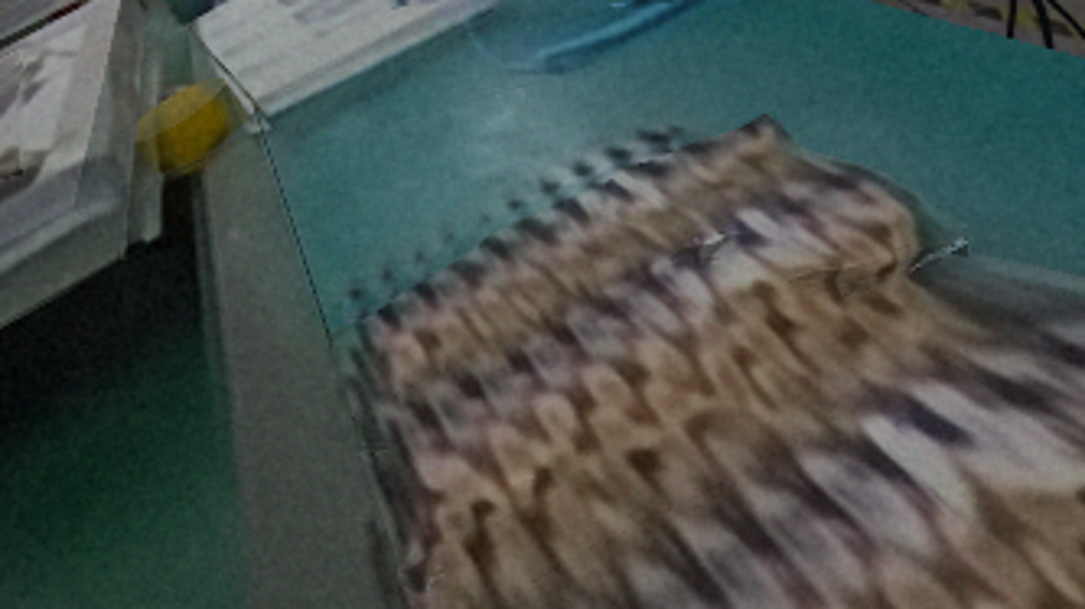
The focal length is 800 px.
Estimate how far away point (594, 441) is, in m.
0.21
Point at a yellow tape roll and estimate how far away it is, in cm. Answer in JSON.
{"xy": [171, 125], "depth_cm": 57.5}
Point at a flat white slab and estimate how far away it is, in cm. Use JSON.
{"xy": [307, 63], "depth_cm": 58.0}
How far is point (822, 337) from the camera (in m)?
0.21
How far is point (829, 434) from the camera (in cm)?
18.5
